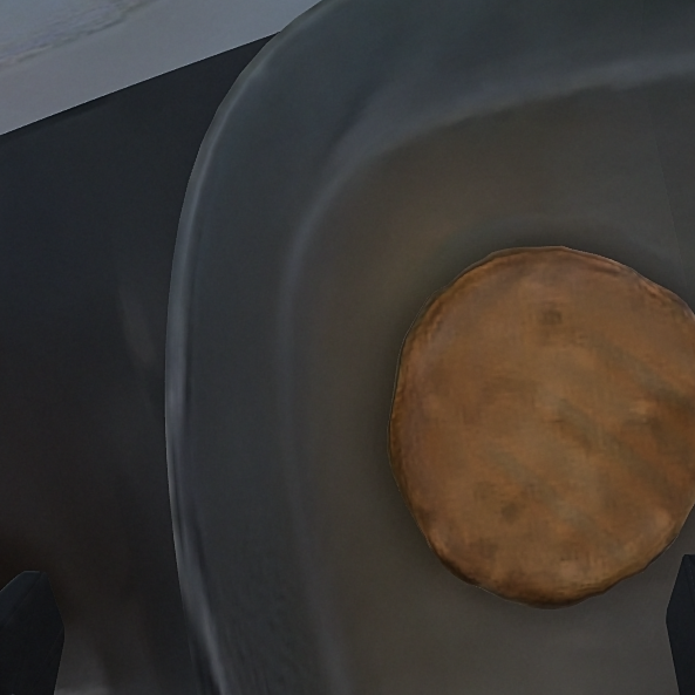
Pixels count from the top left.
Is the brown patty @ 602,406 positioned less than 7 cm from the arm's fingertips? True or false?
false
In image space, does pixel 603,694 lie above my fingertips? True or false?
False.
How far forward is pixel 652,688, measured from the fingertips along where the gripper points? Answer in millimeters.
About 39 mm, forward only.
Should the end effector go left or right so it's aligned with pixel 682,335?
Right, judging by the image.
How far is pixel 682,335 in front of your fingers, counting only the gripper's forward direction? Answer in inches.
3.4 in or so.
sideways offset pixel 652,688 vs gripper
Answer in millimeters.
Best guess: 66 mm to the right.
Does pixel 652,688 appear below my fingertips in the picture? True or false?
True.
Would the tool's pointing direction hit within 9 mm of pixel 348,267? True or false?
false
